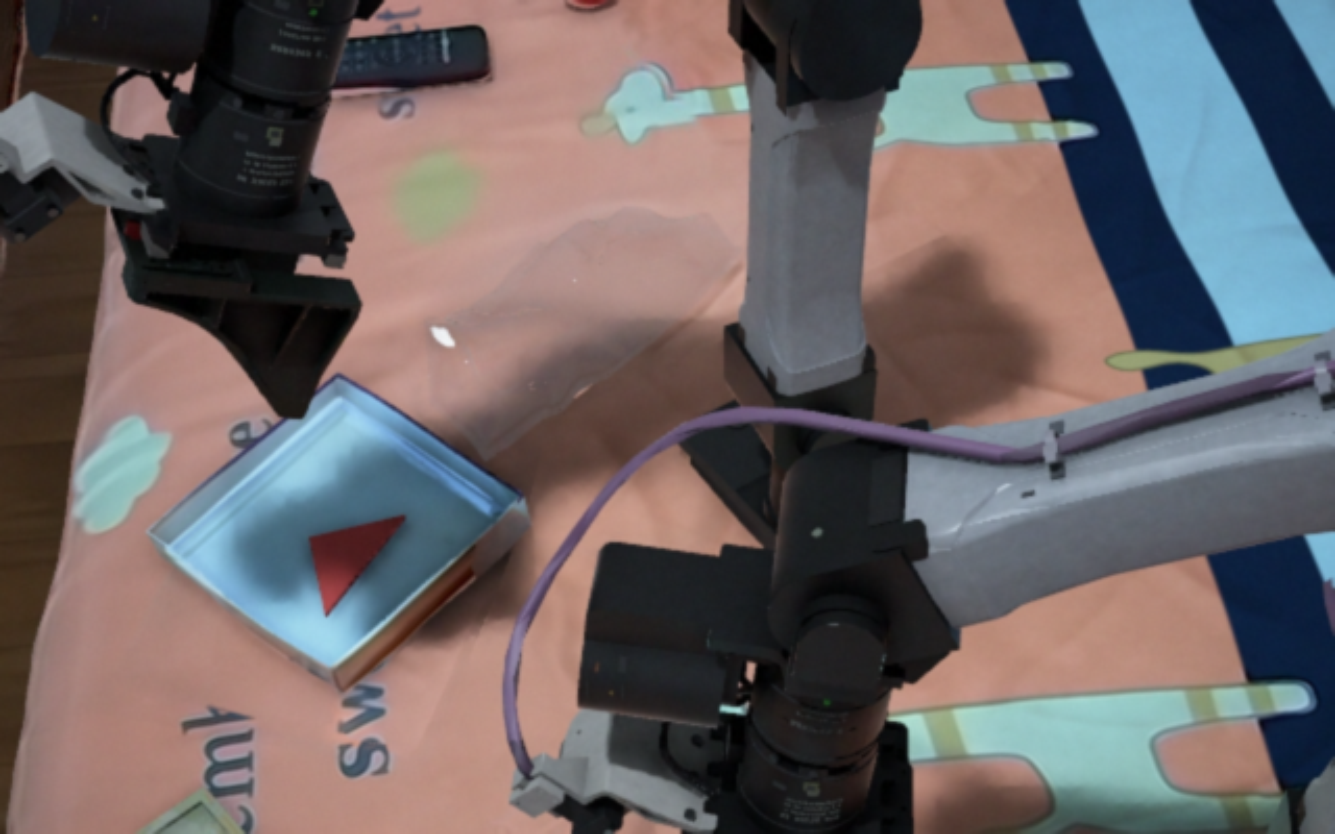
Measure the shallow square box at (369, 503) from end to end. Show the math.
Actual size ≈ 17.4 cm
Edge pixels: (237, 619), (442, 440)
Size in the image = √((442 - 237)² + (619 - 440)²) = 272 px
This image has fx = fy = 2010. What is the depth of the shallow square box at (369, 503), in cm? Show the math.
Distance = focal length · actual size / size in the image = 2010 · 17.4 / 272 = 128.6 cm
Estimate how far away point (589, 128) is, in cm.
151.5
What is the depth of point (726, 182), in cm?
146.2
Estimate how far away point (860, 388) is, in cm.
109.9
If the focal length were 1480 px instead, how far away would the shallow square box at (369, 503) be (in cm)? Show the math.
Distance = focal length · actual size / size in the image = 1480 · 17.4 / 272 = 94.7 cm
